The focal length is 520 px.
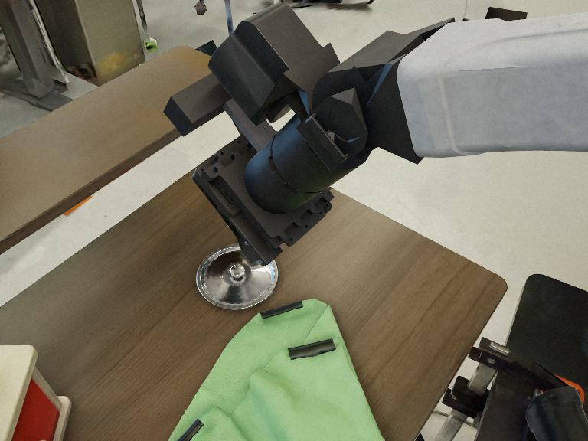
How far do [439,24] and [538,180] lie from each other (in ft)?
5.489

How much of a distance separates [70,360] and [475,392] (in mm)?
438

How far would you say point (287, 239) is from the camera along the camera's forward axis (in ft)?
1.442

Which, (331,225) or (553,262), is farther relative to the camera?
(553,262)

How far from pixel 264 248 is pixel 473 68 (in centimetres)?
25.3

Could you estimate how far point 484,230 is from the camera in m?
1.632

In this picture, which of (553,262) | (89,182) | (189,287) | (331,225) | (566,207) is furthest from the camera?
(566,207)

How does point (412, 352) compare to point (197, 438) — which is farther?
point (412, 352)

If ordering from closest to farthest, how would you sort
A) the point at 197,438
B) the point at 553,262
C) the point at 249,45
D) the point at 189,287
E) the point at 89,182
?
the point at 249,45, the point at 197,438, the point at 89,182, the point at 189,287, the point at 553,262

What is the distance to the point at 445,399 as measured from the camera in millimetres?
610

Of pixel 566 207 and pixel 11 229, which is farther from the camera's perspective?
pixel 566 207

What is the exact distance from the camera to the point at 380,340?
57.3 centimetres

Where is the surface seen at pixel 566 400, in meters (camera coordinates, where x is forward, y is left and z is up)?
(0.456, -0.237, -0.157)

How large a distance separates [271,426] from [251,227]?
0.637 feet

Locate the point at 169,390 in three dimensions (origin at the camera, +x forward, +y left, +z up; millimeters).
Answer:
(532, 127, -173)

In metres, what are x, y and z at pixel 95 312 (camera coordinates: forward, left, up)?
(0.595, 0.226, -0.105)

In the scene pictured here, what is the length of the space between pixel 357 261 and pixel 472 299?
14.1 cm

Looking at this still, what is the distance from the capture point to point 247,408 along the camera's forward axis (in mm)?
512

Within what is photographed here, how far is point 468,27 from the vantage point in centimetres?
26.8

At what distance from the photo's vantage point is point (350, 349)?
1.853ft

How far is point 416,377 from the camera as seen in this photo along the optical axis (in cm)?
54.4

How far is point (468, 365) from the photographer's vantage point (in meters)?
1.320

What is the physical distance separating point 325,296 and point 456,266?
0.171 meters
